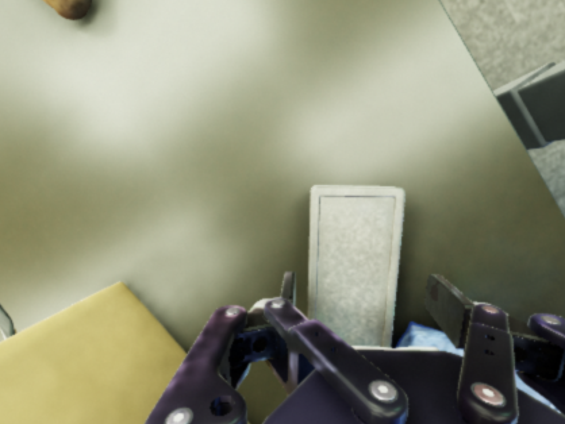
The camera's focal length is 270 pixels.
What lateral offset separates pixel <137, 154> from the gripper's fingertips in mm? 151 millimetres left
Using the camera on the wrist, should the hand be nudged up or down to point right at pixel <219, 29>? up
How far left or right should I steer the arm to line up with pixel <219, 29> in mm? 89 millimetres left
image from the wrist: is it up or down to get on pixel <137, 154> up
How much more must the gripper move forward for its fingers to be level with pixel <137, 154> in mm? 29 millimetres
